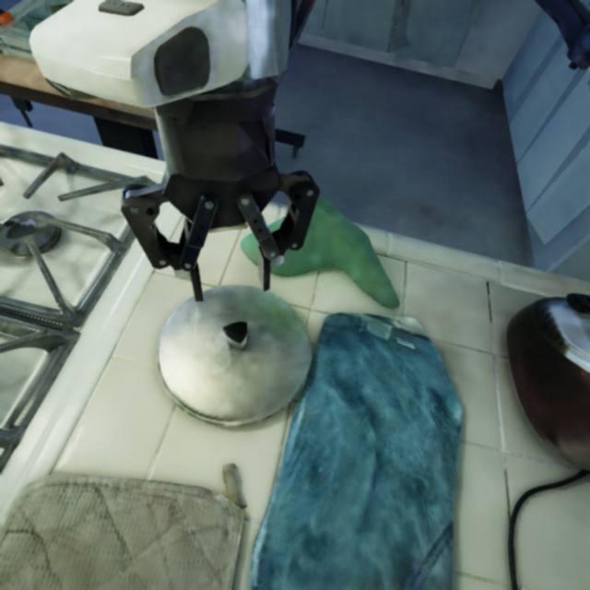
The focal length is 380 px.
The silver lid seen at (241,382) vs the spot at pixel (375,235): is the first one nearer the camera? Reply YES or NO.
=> YES.
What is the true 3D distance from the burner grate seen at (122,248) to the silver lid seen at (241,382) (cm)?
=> 23.3
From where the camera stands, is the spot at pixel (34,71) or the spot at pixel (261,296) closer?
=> spot at pixel (261,296)
